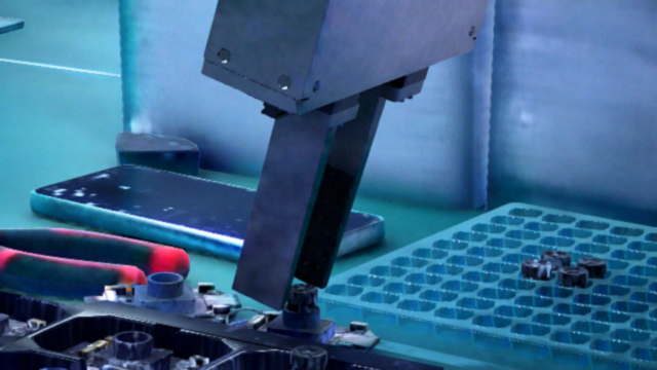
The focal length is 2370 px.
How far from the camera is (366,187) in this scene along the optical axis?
1251 millimetres

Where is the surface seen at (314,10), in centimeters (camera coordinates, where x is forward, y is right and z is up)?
(86.4, -0.5, 6.3)

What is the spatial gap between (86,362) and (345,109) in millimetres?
145

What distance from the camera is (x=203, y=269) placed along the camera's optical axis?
111.5cm

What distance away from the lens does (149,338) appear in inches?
36.86

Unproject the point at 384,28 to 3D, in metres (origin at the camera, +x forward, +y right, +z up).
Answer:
(0.918, 0.022, 0.061)

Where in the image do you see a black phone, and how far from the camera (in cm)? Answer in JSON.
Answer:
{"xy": [162, 198], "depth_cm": 119.4}

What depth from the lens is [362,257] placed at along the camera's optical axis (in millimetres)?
1142

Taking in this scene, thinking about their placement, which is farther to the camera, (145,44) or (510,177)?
(145,44)

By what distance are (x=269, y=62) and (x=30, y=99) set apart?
0.61 m

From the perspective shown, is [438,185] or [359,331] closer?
[359,331]

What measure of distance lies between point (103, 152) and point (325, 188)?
36.9cm

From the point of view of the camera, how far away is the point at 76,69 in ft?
5.10

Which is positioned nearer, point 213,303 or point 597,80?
point 213,303

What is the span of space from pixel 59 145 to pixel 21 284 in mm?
289

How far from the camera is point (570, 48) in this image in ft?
3.87

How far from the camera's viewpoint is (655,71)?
3.811ft

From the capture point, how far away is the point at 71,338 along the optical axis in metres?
0.97
